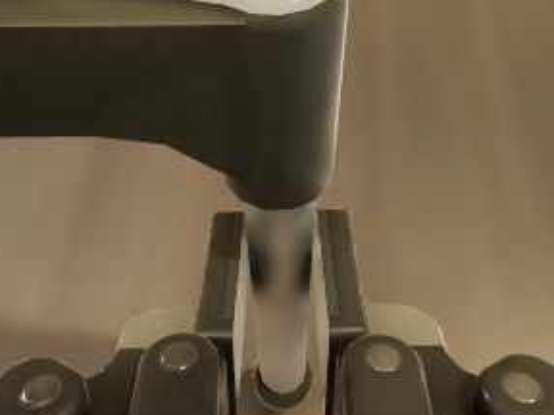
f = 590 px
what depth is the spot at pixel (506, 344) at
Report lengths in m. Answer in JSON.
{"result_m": 0.210}
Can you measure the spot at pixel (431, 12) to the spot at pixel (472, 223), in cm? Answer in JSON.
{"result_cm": 12.6}
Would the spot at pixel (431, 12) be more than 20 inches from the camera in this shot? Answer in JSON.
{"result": false}
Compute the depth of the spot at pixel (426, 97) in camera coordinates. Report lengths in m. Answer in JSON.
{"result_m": 0.269}
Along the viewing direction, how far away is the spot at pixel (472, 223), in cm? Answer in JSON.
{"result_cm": 23.4}
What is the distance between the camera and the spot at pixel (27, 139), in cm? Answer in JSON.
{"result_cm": 26.3}
